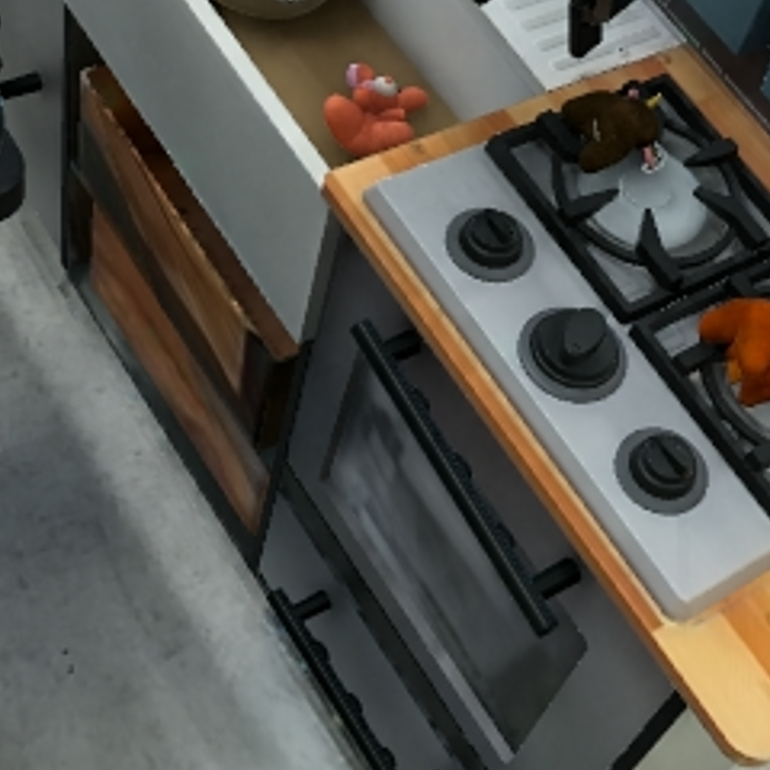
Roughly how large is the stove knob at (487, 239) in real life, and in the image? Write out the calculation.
True size ≈ 3.4 cm
Opposite edges: (458, 239), (522, 239)
Size in pixels = 522 - 458 = 64 px
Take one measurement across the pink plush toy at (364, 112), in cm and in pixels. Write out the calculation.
True size ≈ 5.7 cm
Opposite edges: (328, 96), (413, 133)
Size in pixels = √((413 - 328)² + (133 - 96)²) = 93 px
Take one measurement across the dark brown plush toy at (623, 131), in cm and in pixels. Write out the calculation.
True size ≈ 5.0 cm
Opposite edges: (574, 134), (660, 129)
Size in pixels = √((660 - 574)² + (134 - 129)²) = 86 px
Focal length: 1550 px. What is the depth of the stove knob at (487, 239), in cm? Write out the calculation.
Depth = focal length · true size / size in pixels = 1550 · 3.4 / 64 = 82.3 cm
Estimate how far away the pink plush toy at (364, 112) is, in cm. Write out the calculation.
Depth = focal length · true size / size in pixels = 1550 · 5.7 / 93 = 95.0 cm
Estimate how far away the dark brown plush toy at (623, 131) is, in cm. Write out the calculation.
Depth = focal length · true size / size in pixels = 1550 · 5.0 / 86 = 90.1 cm
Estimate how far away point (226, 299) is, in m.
1.083
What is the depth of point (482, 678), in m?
1.006
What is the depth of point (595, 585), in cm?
82.8
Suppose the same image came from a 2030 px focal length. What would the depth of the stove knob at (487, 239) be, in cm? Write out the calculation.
Depth = focal length · true size / size in pixels = 2030 · 3.4 / 64 = 107.8 cm
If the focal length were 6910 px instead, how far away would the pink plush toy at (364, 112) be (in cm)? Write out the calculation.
Depth = focal length · true size / size in pixels = 6910 · 5.7 / 93 = 423.5 cm
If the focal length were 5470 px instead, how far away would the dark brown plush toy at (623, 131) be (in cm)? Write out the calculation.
Depth = focal length · true size / size in pixels = 5470 · 5.0 / 86 = 318.0 cm
